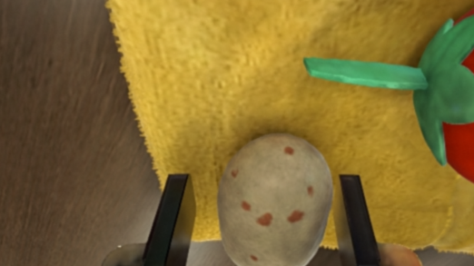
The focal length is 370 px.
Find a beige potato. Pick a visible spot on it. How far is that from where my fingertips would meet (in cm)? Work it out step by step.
Where the fingertips would meet: pixel (263, 184), depth ≈ 13.9 cm
Beige potato: pixel (279, 202), depth ≈ 10.5 cm
Ahead = object depth - fingertip depth = 10.5 - 13.9 = -3.4 cm
Right of the fingertips ≈ 0.5 cm
Down from the fingertips ≈ 0.0 cm
Total distance = √(ahead² + right² + down²) = √((-3.4)² + 0.5² + 0.0²) = 3.4 cm
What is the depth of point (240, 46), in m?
0.107
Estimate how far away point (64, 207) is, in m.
0.196
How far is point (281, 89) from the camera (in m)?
0.118
